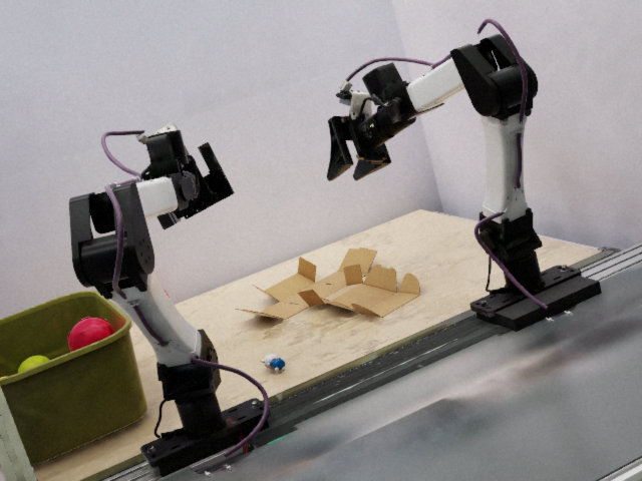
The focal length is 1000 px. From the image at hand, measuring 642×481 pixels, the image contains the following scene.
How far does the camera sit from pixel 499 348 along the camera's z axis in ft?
5.25

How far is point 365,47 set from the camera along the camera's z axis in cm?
242.7

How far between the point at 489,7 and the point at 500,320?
0.74 metres

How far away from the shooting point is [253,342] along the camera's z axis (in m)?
1.94

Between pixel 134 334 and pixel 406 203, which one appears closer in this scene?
pixel 134 334

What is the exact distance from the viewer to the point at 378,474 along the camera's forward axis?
1318 mm

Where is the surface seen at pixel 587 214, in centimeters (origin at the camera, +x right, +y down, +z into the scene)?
(54.1, -5.2, 202.9)

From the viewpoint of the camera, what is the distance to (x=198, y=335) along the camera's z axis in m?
1.50

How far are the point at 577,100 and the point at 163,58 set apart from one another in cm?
91.0

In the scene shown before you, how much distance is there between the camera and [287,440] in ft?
4.87

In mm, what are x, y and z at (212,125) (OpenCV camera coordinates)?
(-250, -264, 2299)

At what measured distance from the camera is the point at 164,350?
145.7cm

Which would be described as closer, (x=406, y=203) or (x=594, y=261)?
(x=594, y=261)

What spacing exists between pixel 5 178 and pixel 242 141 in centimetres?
53.8

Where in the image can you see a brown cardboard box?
(352, 293)

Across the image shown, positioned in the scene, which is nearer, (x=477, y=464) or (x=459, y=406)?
(x=477, y=464)

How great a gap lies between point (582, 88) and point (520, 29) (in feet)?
0.66

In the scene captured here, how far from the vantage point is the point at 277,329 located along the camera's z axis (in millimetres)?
1976
